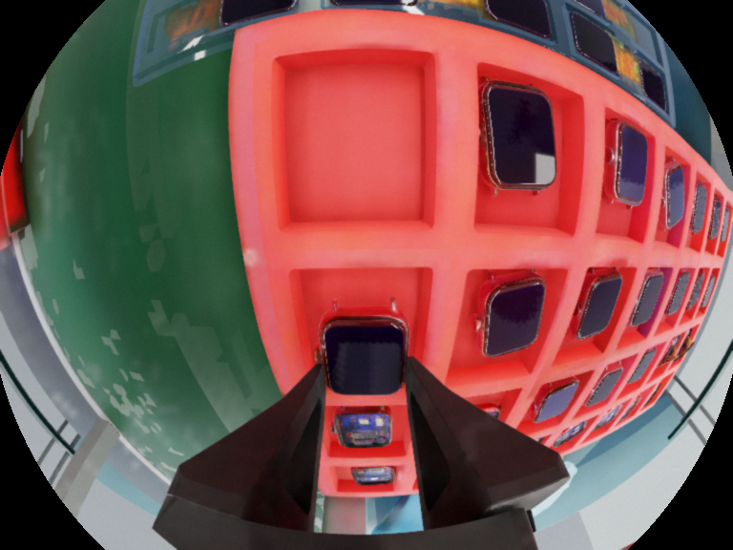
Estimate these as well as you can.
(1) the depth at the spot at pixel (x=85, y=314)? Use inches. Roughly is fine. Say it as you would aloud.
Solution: six inches
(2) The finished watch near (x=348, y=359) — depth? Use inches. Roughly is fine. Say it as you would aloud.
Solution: four inches
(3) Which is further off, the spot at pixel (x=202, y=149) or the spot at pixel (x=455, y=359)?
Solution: the spot at pixel (x=455, y=359)
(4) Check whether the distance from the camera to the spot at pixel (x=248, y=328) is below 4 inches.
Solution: nope
